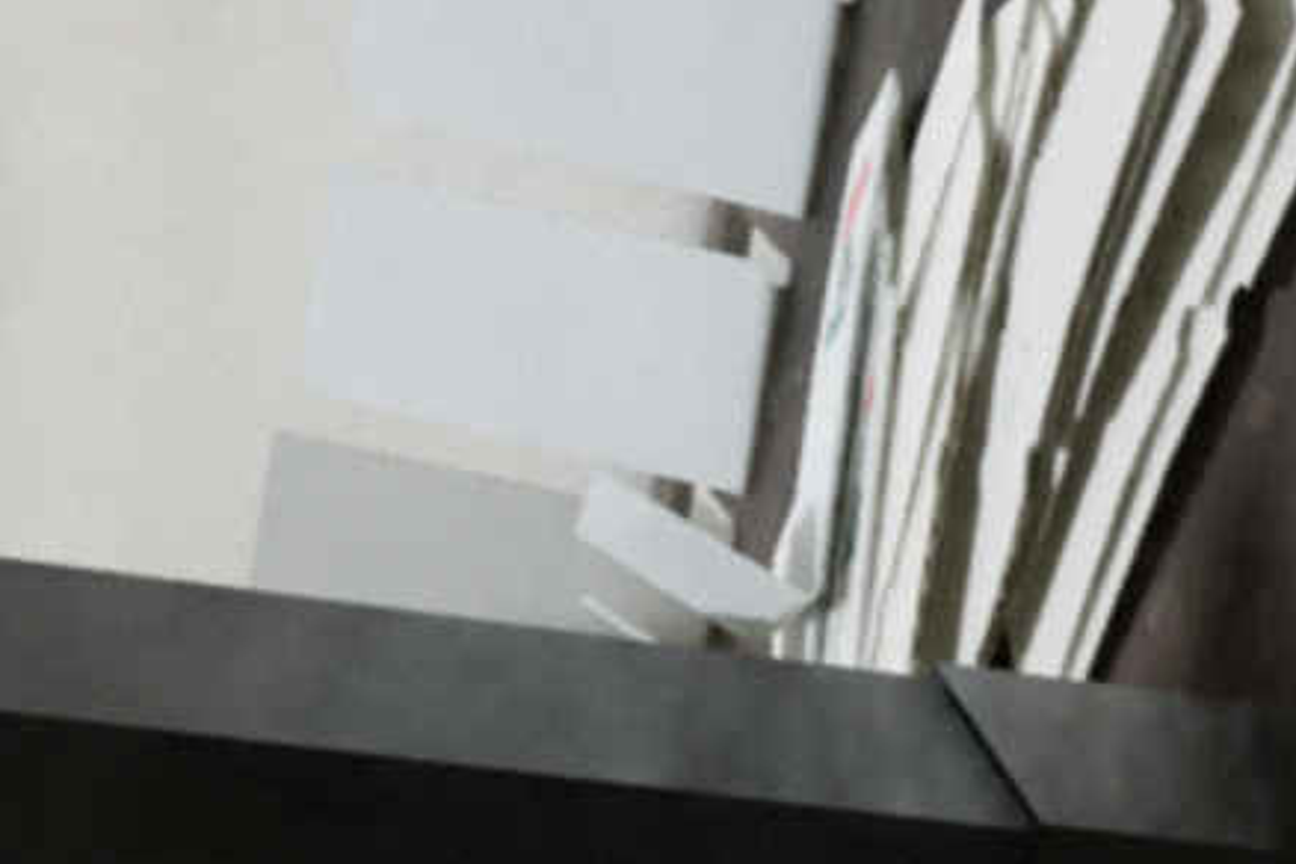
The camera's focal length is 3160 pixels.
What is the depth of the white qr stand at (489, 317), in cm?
138.0
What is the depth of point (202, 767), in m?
0.492
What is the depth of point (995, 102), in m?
1.020
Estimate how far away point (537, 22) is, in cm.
131.6
